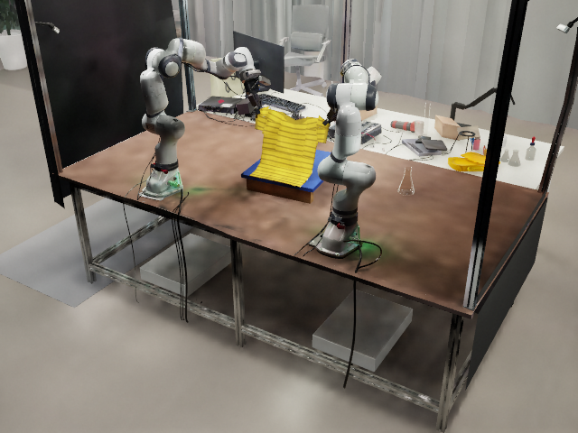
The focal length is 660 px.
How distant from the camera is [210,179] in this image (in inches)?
142.11

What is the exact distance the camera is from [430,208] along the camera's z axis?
3.301 m

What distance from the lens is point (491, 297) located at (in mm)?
2729

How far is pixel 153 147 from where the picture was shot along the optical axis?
13.107 feet

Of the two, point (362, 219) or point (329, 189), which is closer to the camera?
point (362, 219)

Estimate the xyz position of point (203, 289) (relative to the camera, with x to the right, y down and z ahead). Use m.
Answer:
(-0.509, 0.434, 3.943)

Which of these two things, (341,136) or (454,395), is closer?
(341,136)

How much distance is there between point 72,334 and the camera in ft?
11.753

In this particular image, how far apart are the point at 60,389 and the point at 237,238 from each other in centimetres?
115.6

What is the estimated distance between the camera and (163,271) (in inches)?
154.58

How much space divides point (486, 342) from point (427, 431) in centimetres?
48.8

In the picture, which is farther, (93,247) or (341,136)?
(93,247)

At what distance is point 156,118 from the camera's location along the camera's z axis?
130.65 inches

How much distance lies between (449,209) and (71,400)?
2053mm

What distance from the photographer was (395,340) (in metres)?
3.460

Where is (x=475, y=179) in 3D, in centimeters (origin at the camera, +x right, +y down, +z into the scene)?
(101.1, -19.8, 358.4)

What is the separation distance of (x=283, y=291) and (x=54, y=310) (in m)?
1.312
